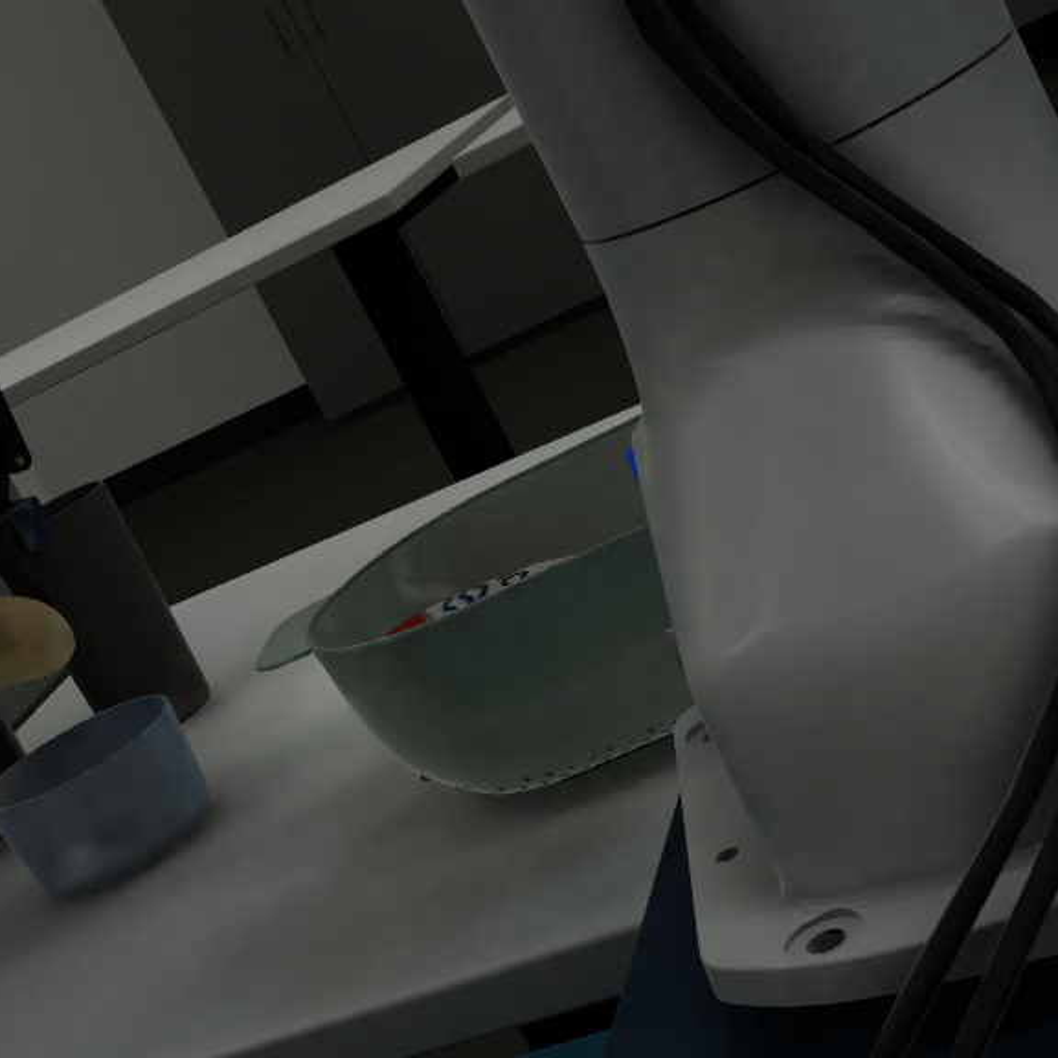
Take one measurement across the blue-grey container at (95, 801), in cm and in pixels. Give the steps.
True size: about 10.5 cm
Edges: (12, 851), (189, 745)
Apparent size = sqrt((189 - 12)^2 + (851 - 745)^2) = 206 px
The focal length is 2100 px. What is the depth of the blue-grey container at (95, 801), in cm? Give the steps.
Depth = focal length * true size / apparent size = 2100 * 10.5 / 206 = 107.0 cm
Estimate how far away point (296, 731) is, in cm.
113.8
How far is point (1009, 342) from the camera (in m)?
0.42
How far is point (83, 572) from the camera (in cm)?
124.7
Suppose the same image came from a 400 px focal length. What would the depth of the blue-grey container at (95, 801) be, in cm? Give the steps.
Depth = focal length * true size / apparent size = 400 * 10.5 / 206 = 20.4 cm
